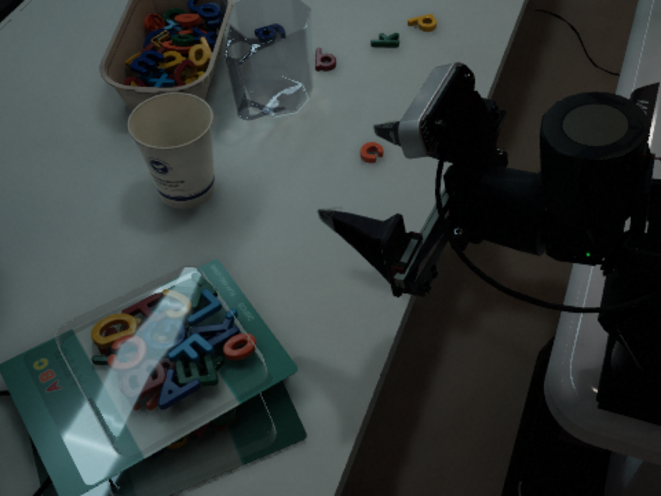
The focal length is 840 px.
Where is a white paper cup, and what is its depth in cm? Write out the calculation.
Position in the image: (163, 139)
Opposite edges: (157, 95), (208, 199)
Size in the image = √((208 − 157)² + (199 − 95)²) = 116 px
Actual size ≈ 10.4 cm
Distance from the camera = focal length × actual size ÷ size in the image = 840 × 10.4 ÷ 116 = 75.3 cm
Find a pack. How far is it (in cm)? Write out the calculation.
Position in the image: (203, 356)
Opposite edges: (29, 433), (253, 306)
Size in the image = √((253 − 29)² + (433 − 306)²) = 257 px
Actual size ≈ 18.7 cm
Distance from the camera = focal length × actual size ÷ size in the image = 840 × 18.7 ÷ 257 = 61.1 cm
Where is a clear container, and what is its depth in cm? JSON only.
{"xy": [265, 57], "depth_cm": 80.1}
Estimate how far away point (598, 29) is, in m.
2.231
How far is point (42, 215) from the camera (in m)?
0.774
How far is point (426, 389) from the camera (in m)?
1.518
